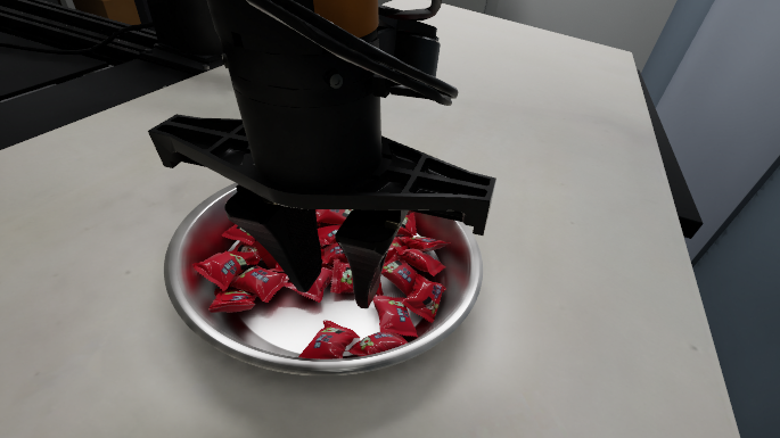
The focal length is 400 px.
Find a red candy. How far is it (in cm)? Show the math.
Position in the image: (419, 259)
Edges: (395, 247), (441, 270)
Size in the image = √((441 − 395)² + (270 − 247)²) = 51 px
Physical size ≈ 4.4 cm
Depth = focal length × physical size / size in the image = 400 × 4.4 / 51 = 34.5 cm
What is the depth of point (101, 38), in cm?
63.0
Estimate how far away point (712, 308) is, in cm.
88.1
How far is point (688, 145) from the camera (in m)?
1.276
